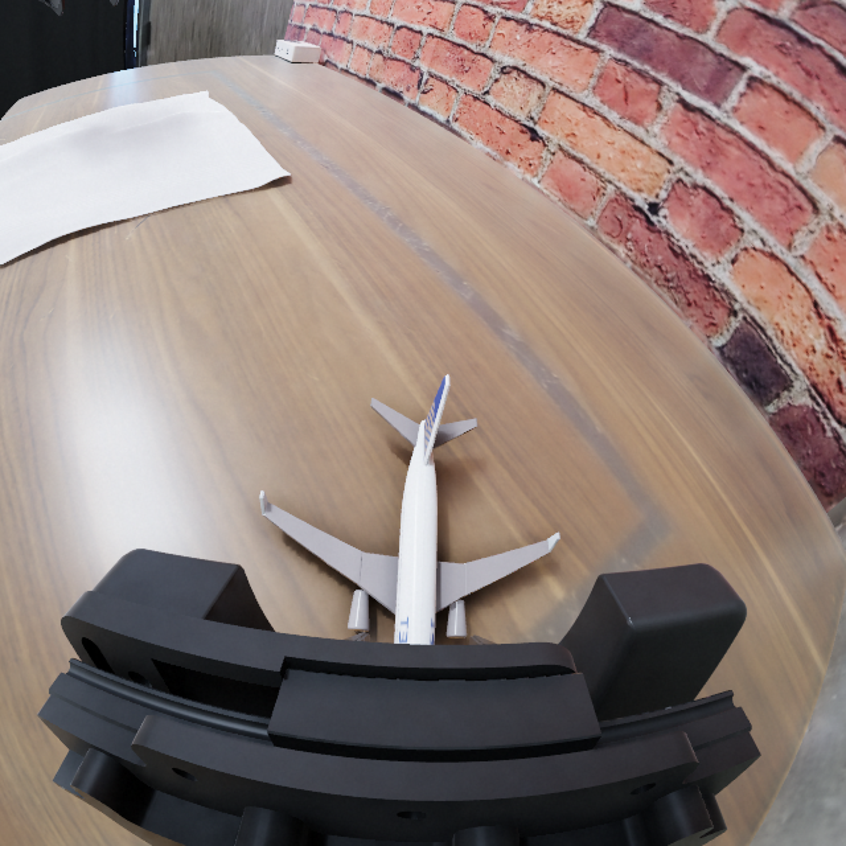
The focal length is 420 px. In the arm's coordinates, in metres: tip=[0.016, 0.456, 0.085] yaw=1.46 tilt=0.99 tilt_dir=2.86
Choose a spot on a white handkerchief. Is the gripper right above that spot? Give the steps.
White handkerchief: at (126, 181)
Going straight down, the gripper lands at: (416, 644)
Gap right in the picture ~ -0.295 m
Gap up in the picture ~ 0.323 m
Picture right, in the arm's axes = (cos(yaw), sin(yaw)) = (cos(1.46), sin(1.46)) = (0.111, 0.994)
Picture up, in the arm's axes = (-sin(yaw), cos(yaw)) = (-0.994, 0.111)
Move = gap right * picture right + gap up * picture up = -0.295 * (0.111, 0.994) + 0.323 * (-0.994, 0.111) = (-0.354, -0.257) m
Goal = tip + move = (0.016, 0.456) + (-0.354, -0.257) = (-0.338, 0.199) m
Length of the move = sqrt((-0.354)**2 + (-0.257)**2) = 0.437 m
Lined up (within 0.02 m)? 0.437 >= 0.02, so no
